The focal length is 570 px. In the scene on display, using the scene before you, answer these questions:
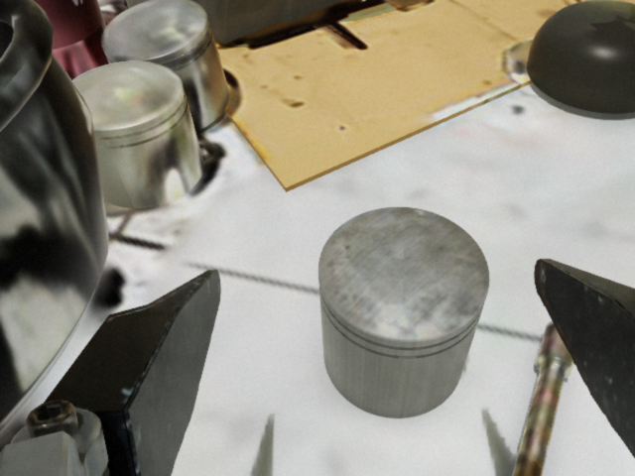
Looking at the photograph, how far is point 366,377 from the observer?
18.6cm

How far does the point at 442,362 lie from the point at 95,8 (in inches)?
10.78

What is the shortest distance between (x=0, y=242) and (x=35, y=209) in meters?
0.015

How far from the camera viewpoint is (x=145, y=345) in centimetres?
8.7

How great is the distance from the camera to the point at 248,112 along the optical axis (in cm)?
32.1

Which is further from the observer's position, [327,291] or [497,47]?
[497,47]

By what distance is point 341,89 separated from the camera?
0.332 meters

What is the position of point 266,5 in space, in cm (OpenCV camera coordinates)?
(-3.2, -14.6, 35.7)

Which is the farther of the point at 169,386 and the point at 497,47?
the point at 497,47

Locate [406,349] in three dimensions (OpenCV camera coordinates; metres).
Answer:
(0.026, 0.033, 0.167)

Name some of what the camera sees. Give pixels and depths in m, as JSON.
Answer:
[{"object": "grey piston", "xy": [397, 354], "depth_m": 0.169}]

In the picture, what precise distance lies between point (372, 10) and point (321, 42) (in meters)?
0.052

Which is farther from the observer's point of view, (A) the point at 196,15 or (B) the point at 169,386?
(A) the point at 196,15

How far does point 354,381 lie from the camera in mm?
193

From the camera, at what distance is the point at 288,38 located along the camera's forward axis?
37.2 centimetres

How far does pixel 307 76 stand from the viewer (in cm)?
34.2

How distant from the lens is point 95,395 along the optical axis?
0.247 feet

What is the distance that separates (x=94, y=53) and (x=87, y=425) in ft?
0.997
